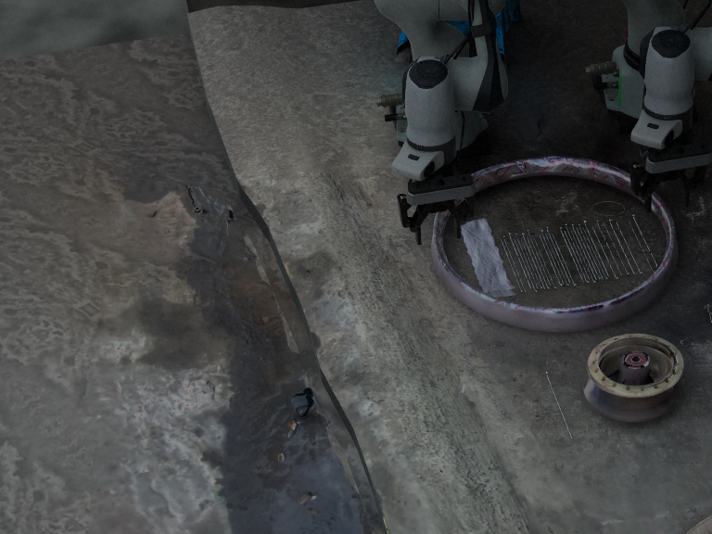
Q: the depth at the beige wheel hub at [623, 368]? Tell me briefly.
A: Its depth is about 3.09 m.
Q: Is the surface at [184, 18] set back farther from the camera than the surface at [1, 341]?
A: yes
Q: Which is closer to where the photo was taken from, the surface at [52, 17] or the surface at [108, 371]? Tell me briefly.
A: Pretty sure it's the surface at [108, 371].
